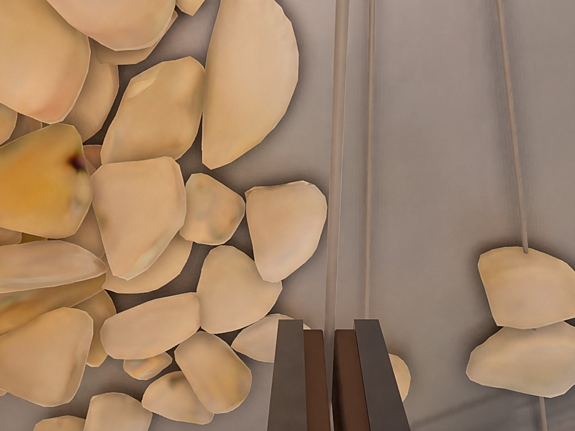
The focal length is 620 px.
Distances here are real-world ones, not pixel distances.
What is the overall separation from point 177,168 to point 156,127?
1.2 centimetres

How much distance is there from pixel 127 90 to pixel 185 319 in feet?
0.25

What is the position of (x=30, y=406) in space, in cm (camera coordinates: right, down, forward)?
(-10.3, 7.6, 24.7)

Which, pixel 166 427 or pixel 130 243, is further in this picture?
pixel 166 427

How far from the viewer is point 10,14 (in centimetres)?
13.6

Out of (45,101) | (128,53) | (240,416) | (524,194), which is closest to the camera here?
(45,101)

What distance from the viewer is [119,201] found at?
0.17 m

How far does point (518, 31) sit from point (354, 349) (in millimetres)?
119

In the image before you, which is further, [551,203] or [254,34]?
[551,203]

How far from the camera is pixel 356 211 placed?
0.20 metres

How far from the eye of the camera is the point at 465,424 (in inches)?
9.88

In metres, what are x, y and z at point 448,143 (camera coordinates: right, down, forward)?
(0.049, -0.022, 0.186)

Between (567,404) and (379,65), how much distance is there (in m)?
0.16

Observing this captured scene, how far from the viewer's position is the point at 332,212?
0.08m

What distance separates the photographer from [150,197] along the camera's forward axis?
16.3 cm

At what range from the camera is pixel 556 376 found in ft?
0.71

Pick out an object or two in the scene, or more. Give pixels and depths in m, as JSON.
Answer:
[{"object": "skewer", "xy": [343, 25], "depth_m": 0.071}]

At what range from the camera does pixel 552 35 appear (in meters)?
0.17
